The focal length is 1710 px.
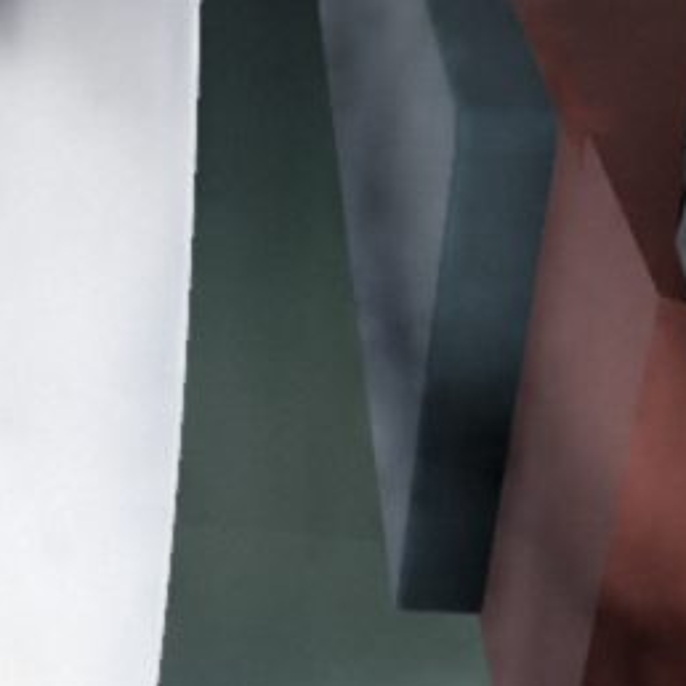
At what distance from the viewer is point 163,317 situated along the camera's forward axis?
0.116 meters

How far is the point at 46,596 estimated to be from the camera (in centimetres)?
11.6

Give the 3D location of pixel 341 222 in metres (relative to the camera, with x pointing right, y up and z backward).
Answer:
(0.000, 0.016, -0.226)

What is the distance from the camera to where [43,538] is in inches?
4.56

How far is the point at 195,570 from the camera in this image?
226 millimetres

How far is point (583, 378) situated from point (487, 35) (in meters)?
0.015

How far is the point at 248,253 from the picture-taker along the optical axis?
8.85 inches

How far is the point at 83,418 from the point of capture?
116 mm

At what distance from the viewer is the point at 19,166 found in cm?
11.5

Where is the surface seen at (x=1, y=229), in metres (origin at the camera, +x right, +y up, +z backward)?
(-0.023, 0.008, -0.115)

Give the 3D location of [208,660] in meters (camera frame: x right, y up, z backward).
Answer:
(-0.018, -0.041, -0.226)

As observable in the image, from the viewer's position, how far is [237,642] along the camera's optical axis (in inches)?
8.91

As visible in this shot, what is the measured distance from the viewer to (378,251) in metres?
0.070
